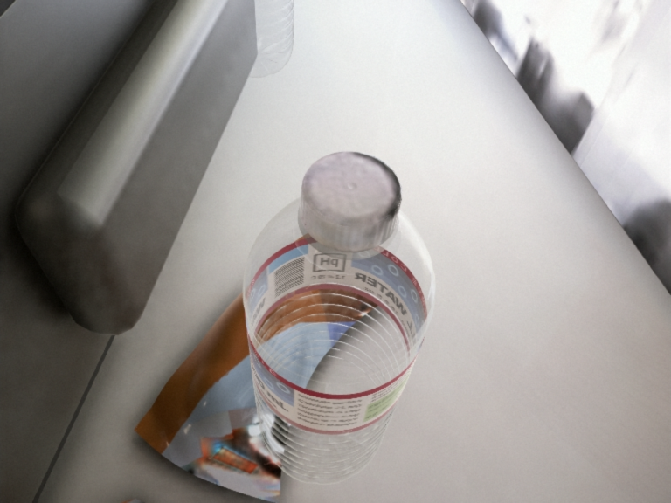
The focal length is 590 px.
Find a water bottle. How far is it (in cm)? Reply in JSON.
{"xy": [313, 359], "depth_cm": 17.6}
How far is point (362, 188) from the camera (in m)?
0.16
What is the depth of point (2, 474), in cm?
23.5
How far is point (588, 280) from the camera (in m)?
0.39
